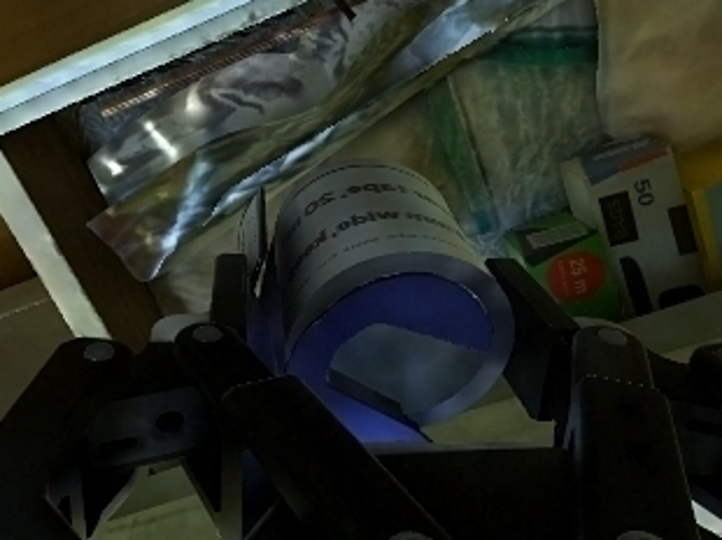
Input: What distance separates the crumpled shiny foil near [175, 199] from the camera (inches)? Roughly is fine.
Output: 15 in.
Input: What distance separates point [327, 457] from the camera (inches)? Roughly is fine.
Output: 3 in.
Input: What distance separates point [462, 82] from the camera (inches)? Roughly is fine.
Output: 16 in.
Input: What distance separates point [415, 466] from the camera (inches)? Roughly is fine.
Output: 4 in.
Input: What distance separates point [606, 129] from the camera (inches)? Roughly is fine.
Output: 17 in.
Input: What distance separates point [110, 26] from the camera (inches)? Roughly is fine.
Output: 40 in.
